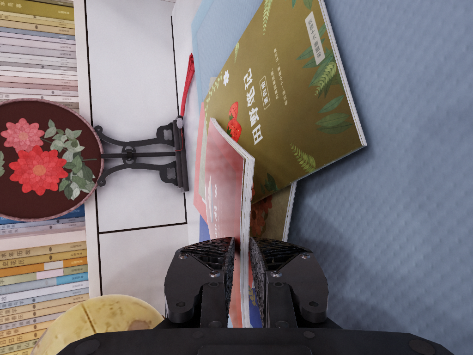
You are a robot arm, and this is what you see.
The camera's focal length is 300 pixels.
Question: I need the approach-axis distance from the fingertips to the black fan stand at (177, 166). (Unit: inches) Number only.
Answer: 16.2

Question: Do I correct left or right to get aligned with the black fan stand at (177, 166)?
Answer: left

